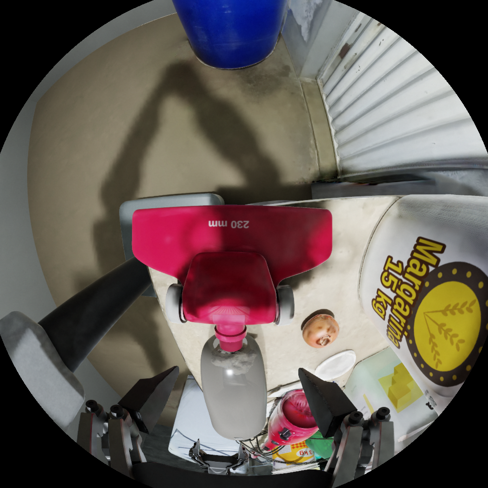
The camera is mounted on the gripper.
### Find the depth of the clear grey dust canister. Use inches. Roughly is fine.
It's about 6 in away.

### In this image, how far are the gripper's fingertips from point x=184, y=249? Use inches. Roughly is fine.
My estimate: 5 in.

### Figure out the distance from the fingertips to the round orange-brown produce. Use inches. Roughly is fine.
Close to 5 in.

### Say whether the arm needs to shift left or right to align with the clear grey dust canister.
Pretty sure it's left.

### Depth estimate for point x=253, y=229, please. Use inches. Roughly is fine.
Roughly 7 in.

### How much must you move, and which ways, to put your fingers on point x=404, y=319? Use inches. Roughly is fine.
6 in to the right, 1 in up and 0 in forward, relative to the hand.

### which way to nudge the arm for point x=253, y=229, left or right
Right, I think.

